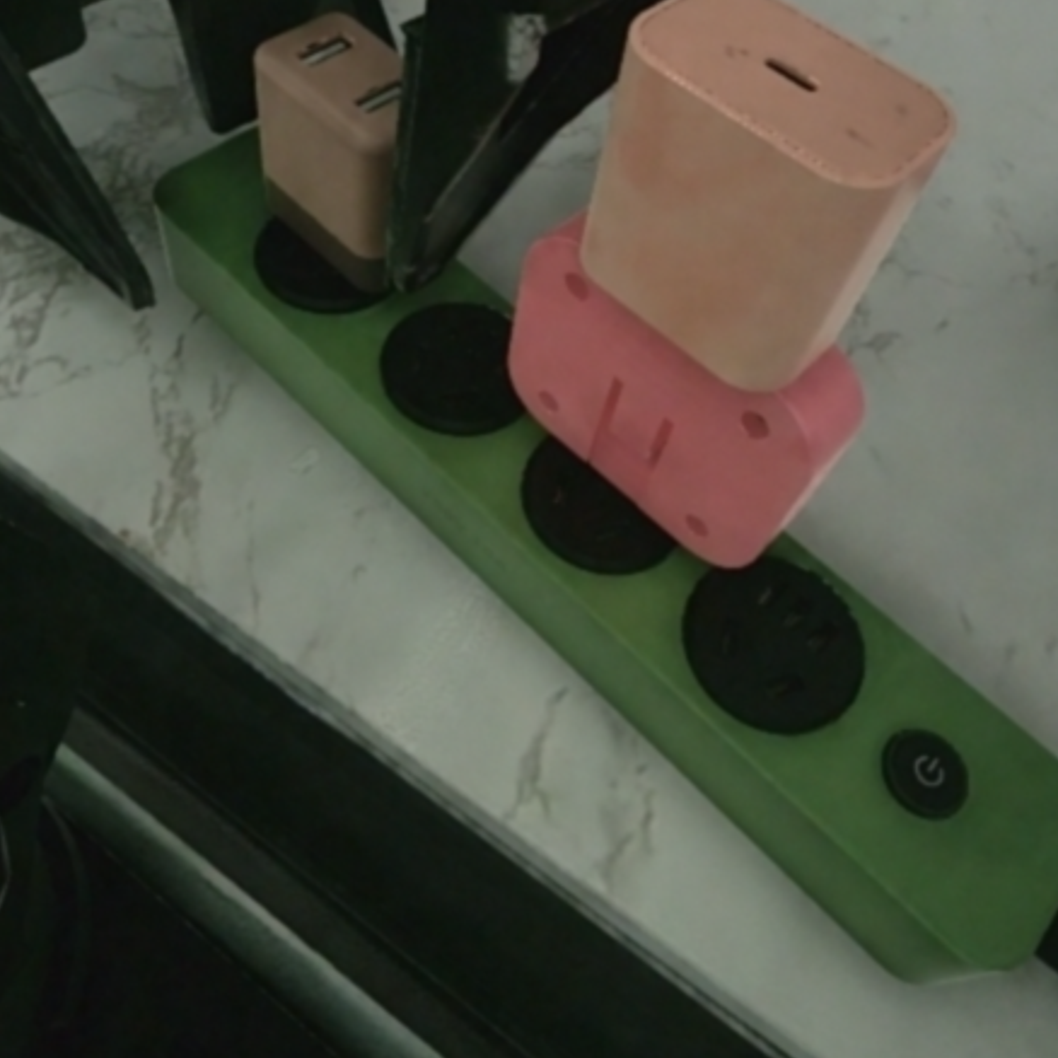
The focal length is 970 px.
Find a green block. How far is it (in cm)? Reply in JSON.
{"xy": [839, 699], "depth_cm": 18.7}
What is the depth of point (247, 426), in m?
0.24
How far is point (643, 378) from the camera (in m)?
0.17
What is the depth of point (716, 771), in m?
0.19
